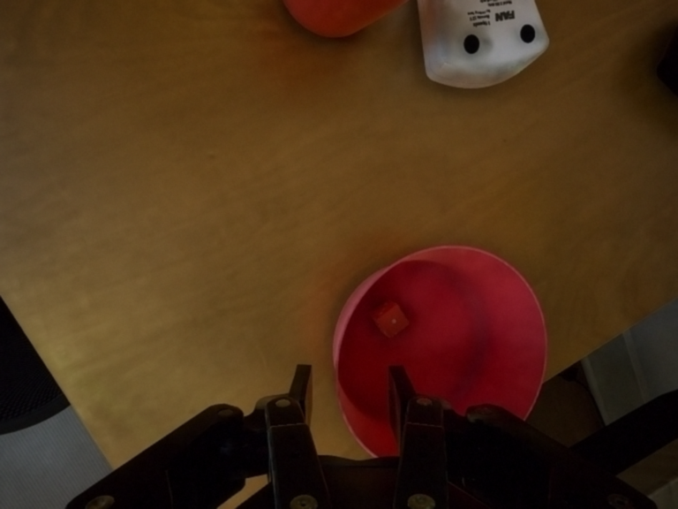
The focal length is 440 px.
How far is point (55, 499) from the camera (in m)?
0.931
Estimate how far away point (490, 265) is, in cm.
23.4
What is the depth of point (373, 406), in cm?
26.4
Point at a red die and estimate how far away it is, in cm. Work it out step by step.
Position in the image: (389, 323)
Opposite edges: (380, 305), (399, 331)
Apparent size = sqrt((399 - 380)^2 + (331 - 305)^2) = 32 px
Actual size ≈ 1.8 cm
Distance from the camera = focal length * actual size / apparent size = 440 * 1.8 / 32 = 24.8 cm
